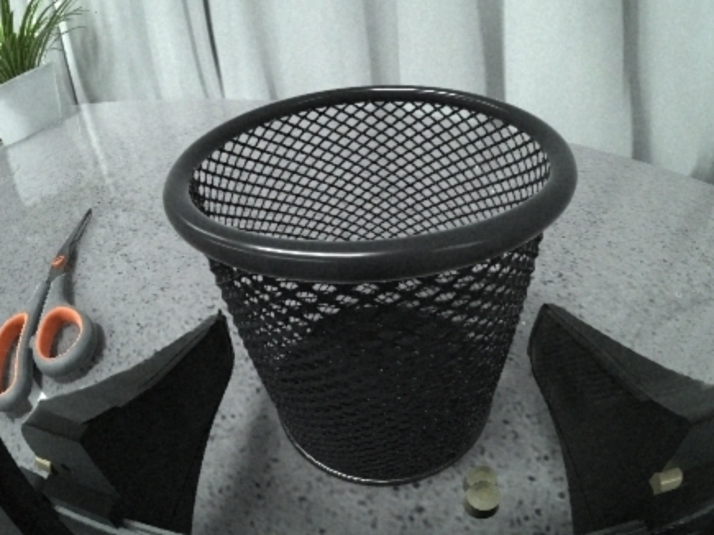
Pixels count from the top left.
Find how much deeper the point at x=347, y=32 is than the point at x=665, y=179 in this image.
(A) 25.8 centimeters
(B) 13.8 centimeters
=> (B) 13.8 centimeters
the camera and the pot plant at x=27, y=91 less than 34 centimeters apart?
(A) Yes
(B) No
=> (B) No
How much more remote from the camera is the point at x=547, y=118 than the point at x=575, y=417?
(A) 27.2 centimeters
(B) 59.7 centimeters
=> (A) 27.2 centimeters
What is the distance between the camera and the black mesh container at x=416, y=417?
(A) 8.4 centimeters
(B) 5.8 centimeters
=> (A) 8.4 centimeters
